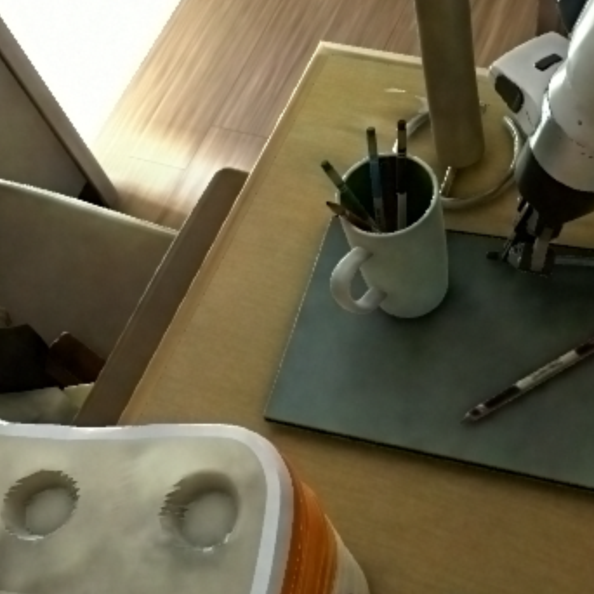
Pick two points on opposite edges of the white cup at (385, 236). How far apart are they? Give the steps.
Actual size ≈ 8.8 cm
Edge pixels: (345, 236), (445, 236)
Apparent size = 445 - 345 = 100 px
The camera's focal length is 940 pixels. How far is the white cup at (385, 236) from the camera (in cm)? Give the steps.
Distance = focal length * actual size / apparent size = 940 * 8.8 / 100 = 82.7 cm
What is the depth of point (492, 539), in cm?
78.9
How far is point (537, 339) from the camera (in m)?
0.843
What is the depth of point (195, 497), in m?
0.561
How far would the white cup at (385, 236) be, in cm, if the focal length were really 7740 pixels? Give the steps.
Distance = focal length * actual size / apparent size = 7740 * 8.8 / 100 = 681.1 cm
